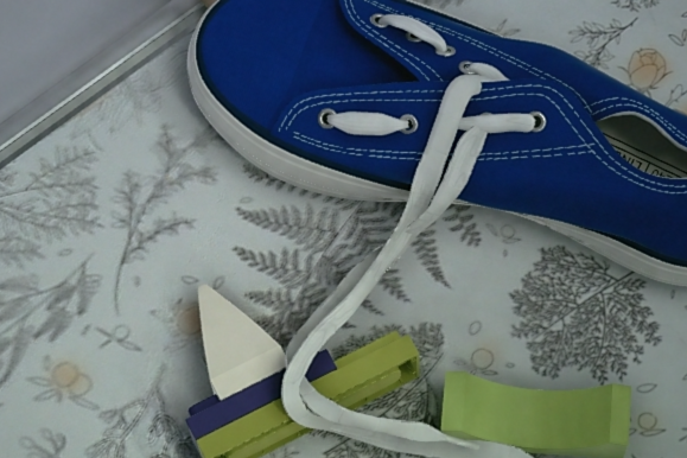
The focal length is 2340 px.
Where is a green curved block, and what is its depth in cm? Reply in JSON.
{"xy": [522, 427], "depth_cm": 95.6}
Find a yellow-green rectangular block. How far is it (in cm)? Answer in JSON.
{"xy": [347, 382], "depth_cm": 94.0}
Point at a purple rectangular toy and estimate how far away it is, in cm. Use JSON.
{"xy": [199, 420], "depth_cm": 93.8}
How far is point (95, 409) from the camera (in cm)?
97.4
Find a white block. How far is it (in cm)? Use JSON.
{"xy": [224, 326], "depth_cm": 95.6}
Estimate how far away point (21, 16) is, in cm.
97.3
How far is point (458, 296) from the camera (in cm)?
98.4
